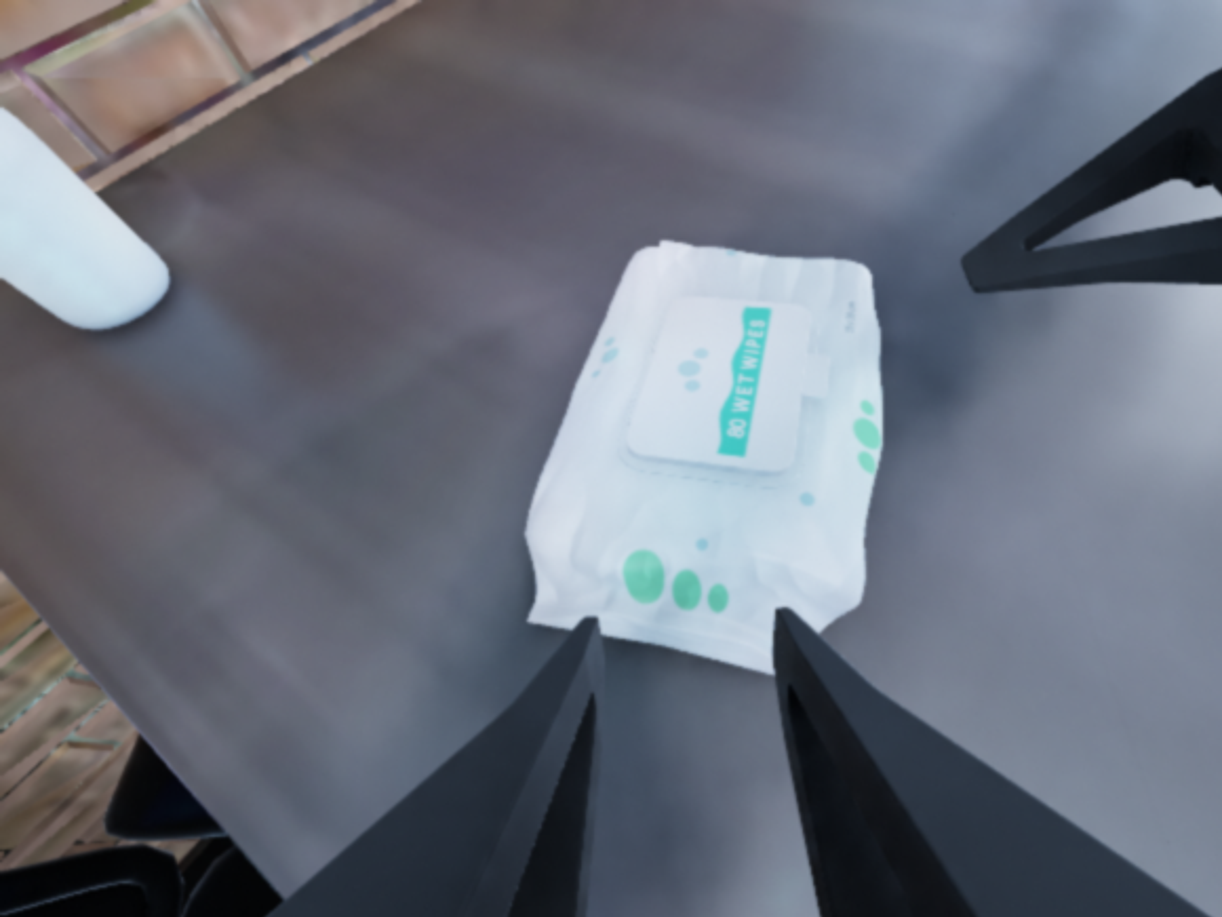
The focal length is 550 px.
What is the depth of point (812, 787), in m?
0.09
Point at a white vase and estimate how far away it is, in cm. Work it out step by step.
Pixel: (43, 249)
Endpoints: (6, 280), (92, 191)
Size in pixels = sqrt((92 - 6)**2 + (280 - 191)**2) = 124 px
Physical size ~ 6.2 cm
Depth = focal length * physical size / size in pixels = 550 * 6.2 / 124 = 27.5 cm
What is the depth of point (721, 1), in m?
0.46
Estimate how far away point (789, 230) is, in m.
0.32
